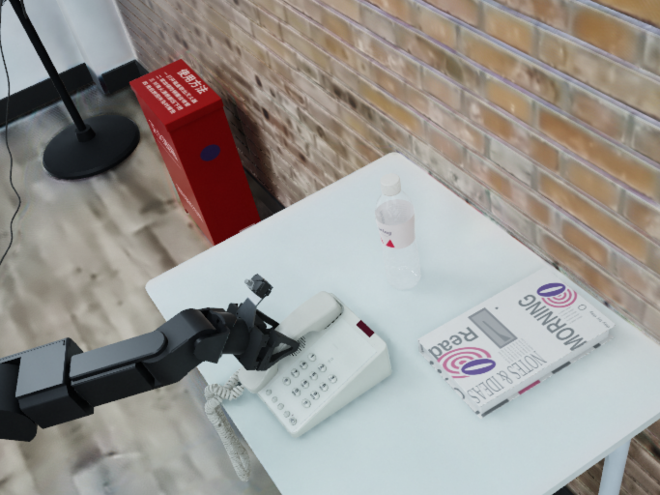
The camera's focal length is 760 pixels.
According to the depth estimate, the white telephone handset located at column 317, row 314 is 1.24 m from the camera.
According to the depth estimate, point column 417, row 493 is 1.06 m from the camera.
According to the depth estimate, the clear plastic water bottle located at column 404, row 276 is 1.33 m from the camera.
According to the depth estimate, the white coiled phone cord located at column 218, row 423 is 1.28 m from the camera.
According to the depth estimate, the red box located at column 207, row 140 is 2.44 m from the camera.
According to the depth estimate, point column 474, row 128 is 1.37 m from the camera.
